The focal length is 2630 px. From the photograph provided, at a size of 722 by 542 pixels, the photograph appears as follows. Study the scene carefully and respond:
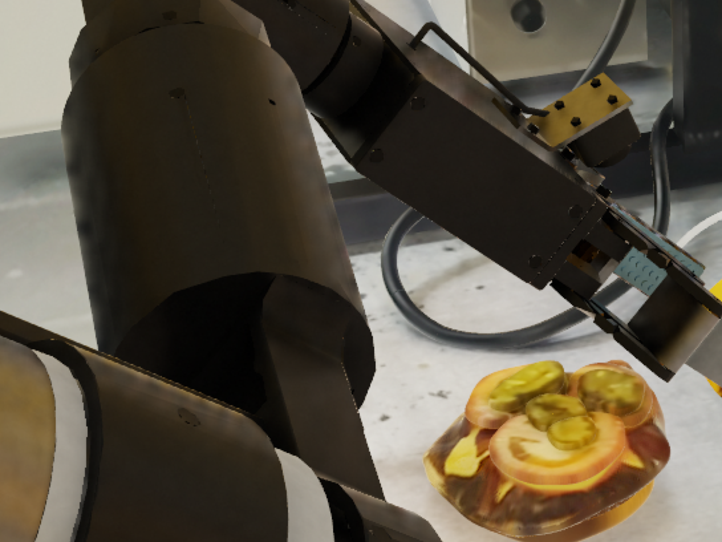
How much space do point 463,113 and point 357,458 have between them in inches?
12.80

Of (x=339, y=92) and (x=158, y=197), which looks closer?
(x=158, y=197)

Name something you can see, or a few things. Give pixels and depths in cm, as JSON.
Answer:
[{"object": "black cable", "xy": [398, 229], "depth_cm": 151.2}, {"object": "tomato topping", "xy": [516, 441], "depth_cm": 129.1}]

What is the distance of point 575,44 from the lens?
66.72 inches

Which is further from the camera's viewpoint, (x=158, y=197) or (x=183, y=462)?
(x=158, y=197)

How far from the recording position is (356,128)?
0.916 meters

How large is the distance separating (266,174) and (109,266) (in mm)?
45

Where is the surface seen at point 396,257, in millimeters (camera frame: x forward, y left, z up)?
(1499, -20, 8)

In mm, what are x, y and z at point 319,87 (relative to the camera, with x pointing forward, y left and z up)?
(918, 15, 64)

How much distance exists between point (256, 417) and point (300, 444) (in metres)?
0.017

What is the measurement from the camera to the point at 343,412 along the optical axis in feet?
2.006

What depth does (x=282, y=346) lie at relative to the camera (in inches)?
24.28

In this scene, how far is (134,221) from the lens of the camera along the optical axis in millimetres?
645

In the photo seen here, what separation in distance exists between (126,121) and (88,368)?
160mm

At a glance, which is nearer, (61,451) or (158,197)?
(61,451)

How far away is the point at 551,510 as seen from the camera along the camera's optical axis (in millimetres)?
1267

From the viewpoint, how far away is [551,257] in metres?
0.945

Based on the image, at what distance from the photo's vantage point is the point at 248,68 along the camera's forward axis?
687mm
